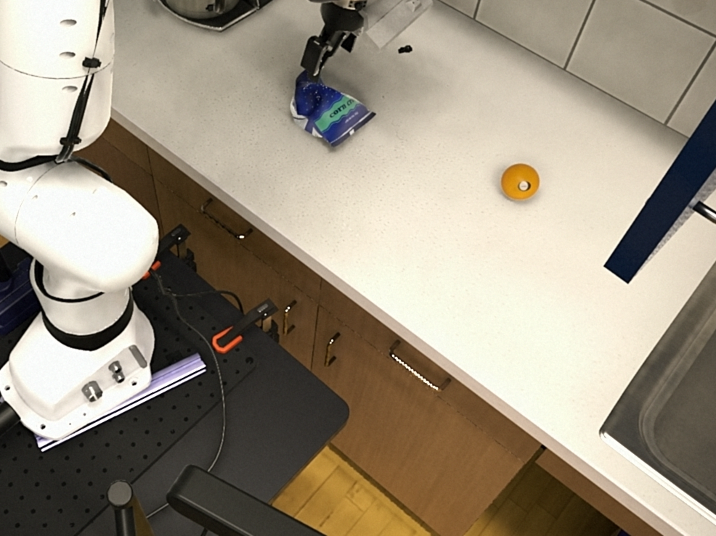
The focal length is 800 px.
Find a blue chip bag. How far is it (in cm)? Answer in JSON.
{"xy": [311, 104], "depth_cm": 138.0}
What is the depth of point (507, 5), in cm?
148.5
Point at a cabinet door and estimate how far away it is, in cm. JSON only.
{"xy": [409, 450], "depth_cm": 159.6}
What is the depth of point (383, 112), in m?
1.433
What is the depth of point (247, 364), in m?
1.179
